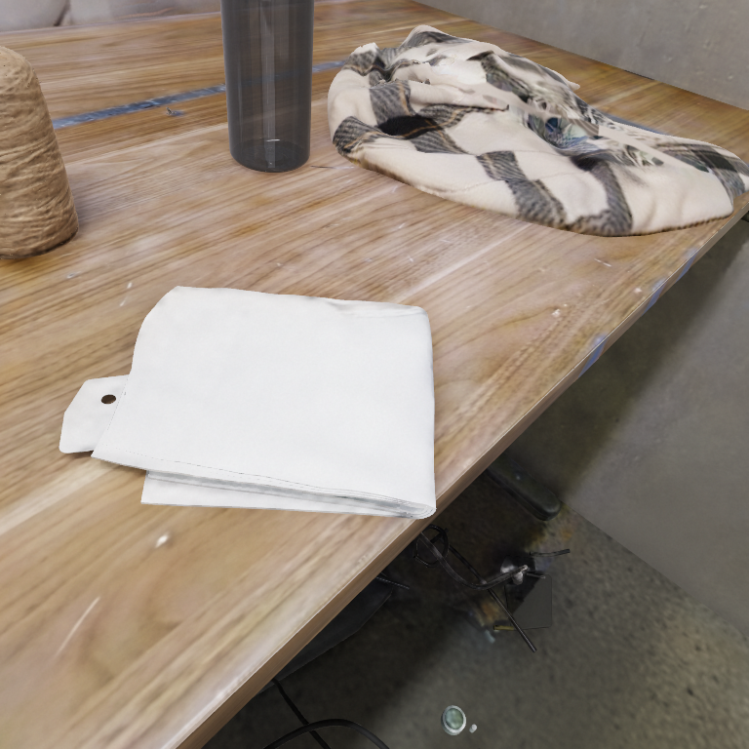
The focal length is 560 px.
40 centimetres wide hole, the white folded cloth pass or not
yes
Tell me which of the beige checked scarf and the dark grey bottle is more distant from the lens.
the beige checked scarf
